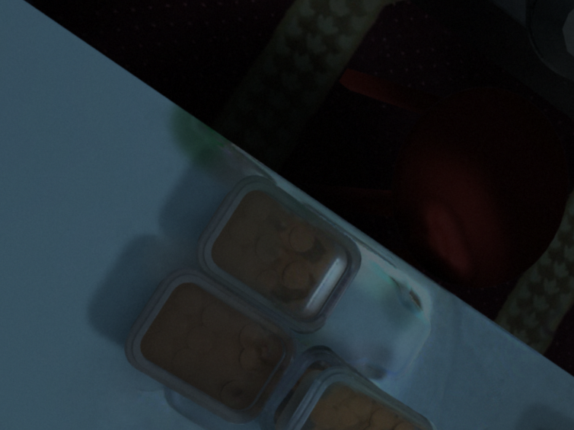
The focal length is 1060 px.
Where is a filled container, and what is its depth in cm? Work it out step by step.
Pixel: (208, 361)
Edges: (144, 305), (276, 388)
Span in pixels = sqrt((276 - 144)**2 + (388 - 305)**2) = 156 px
True span ~ 11.6 cm
Depth = focal length * true span / span in pixels = 1060 * 11.6 / 156 = 78.8 cm
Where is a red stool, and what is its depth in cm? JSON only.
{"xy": [491, 205], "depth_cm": 131.2}
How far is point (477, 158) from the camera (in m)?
1.294
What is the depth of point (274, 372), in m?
0.779
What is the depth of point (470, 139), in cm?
128.6
